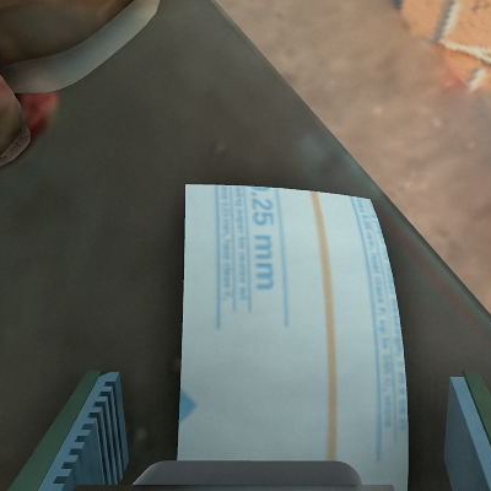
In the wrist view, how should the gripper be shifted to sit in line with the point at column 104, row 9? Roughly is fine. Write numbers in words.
left: five centimetres and up: nine centimetres
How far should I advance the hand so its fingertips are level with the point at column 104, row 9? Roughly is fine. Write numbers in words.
eight centimetres
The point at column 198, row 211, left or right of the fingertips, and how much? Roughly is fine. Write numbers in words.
left: two centimetres
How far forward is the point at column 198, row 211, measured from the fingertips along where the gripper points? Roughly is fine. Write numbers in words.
three centimetres
